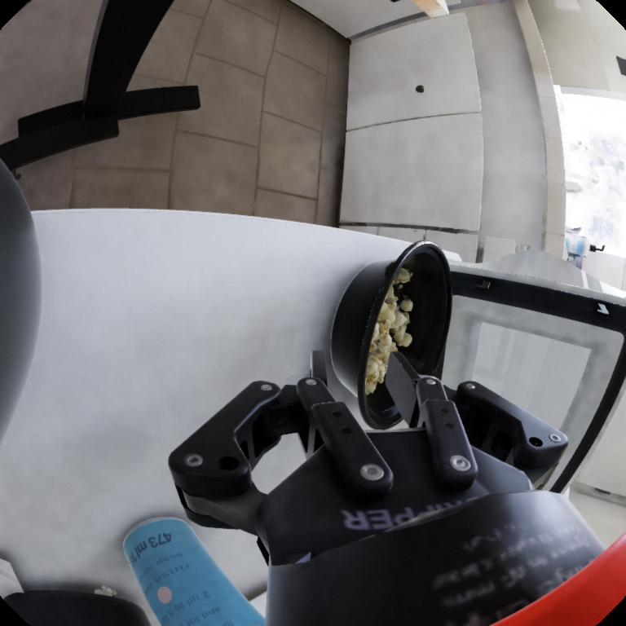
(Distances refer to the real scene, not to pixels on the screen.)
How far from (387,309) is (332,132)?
1224 millimetres

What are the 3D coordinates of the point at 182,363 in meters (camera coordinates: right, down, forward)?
(-0.078, 0.030, 0.160)

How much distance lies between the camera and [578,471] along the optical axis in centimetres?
25.7

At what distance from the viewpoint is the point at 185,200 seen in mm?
809

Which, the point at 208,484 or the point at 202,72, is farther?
the point at 202,72

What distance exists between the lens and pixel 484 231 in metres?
0.80

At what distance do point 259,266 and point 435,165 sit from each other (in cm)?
96.6

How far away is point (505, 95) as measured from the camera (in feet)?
2.08

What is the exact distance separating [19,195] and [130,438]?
0.482 feet

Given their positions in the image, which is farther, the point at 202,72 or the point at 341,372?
the point at 202,72

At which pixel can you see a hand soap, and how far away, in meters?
(570, 240), 0.702 meters

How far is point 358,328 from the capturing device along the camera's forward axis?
0.22 meters

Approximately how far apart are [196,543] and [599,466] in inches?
54.24

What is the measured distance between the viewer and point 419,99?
0.86 meters

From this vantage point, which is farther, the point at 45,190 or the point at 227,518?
the point at 45,190

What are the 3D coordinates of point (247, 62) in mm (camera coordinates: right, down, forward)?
(-247, -942, 787)

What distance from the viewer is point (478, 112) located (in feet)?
2.37

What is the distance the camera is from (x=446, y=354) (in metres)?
0.39
